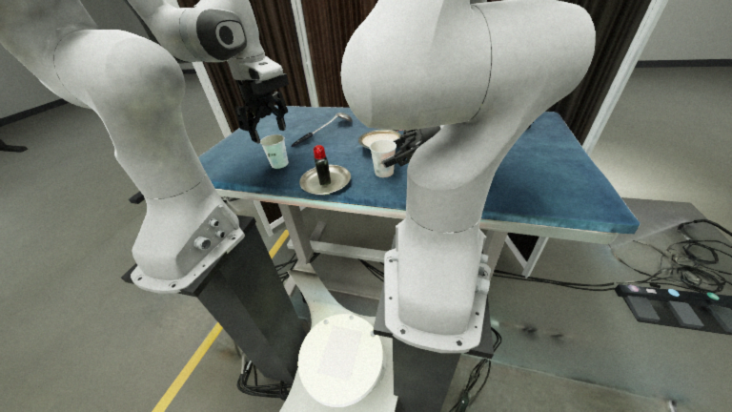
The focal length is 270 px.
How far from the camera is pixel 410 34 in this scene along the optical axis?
0.23 m

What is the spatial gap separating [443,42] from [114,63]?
1.230 ft

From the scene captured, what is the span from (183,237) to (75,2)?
1.184 ft

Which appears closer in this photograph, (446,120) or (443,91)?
(443,91)

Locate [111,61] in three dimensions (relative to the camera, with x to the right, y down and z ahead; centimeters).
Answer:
(-29.9, -17.0, 32.2)

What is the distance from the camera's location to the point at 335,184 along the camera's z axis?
73.8cm

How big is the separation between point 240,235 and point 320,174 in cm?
24.0

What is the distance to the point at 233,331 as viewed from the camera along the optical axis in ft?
2.61

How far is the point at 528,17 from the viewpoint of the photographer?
241mm

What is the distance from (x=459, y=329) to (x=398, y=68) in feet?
1.14

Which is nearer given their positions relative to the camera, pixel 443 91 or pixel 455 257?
pixel 443 91

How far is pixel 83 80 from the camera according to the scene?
1.106 ft

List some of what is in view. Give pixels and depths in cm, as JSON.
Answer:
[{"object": "silver metal plate", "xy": [312, 187], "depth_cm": 73.5}, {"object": "paper cup", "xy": [272, 148], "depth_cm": 77.7}]

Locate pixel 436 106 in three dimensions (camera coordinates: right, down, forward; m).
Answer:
(0.066, -0.094, 0.257)

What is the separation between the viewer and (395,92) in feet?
0.80

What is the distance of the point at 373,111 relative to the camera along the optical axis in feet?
0.85

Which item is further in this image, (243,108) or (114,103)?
(243,108)

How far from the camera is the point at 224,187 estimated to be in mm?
797
